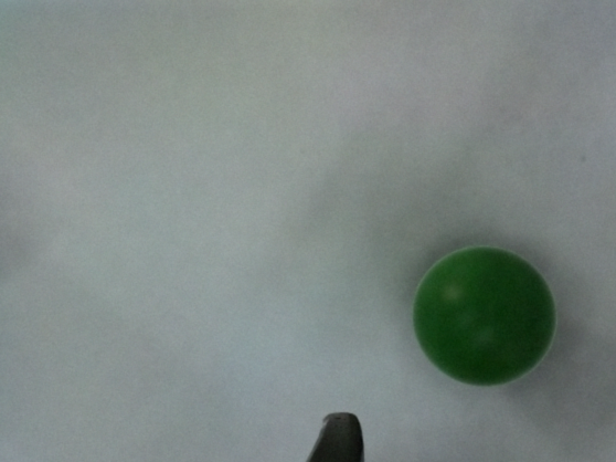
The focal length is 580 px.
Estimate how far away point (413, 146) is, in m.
0.201
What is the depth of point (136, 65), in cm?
19.8
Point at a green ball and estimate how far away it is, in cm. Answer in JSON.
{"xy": [491, 327], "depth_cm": 16.0}
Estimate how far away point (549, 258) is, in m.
0.204
